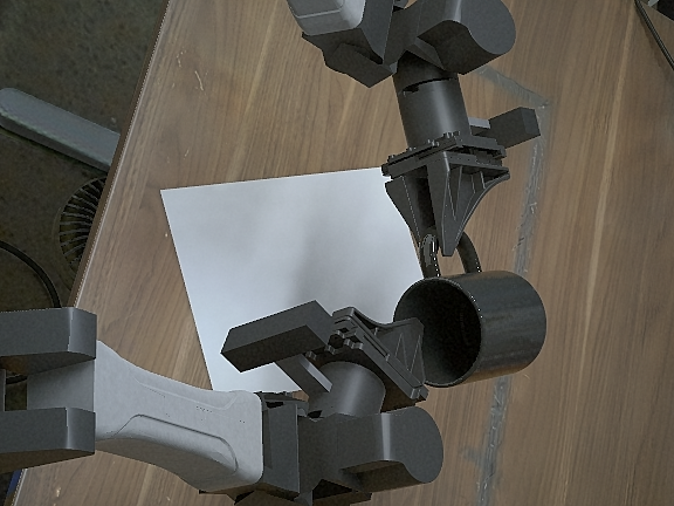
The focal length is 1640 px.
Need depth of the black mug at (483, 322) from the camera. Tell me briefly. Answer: Roughly 1.31 metres.
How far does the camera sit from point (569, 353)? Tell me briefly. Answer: Looks like 1.78 metres.
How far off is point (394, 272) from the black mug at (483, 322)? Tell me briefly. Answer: About 0.38 metres.
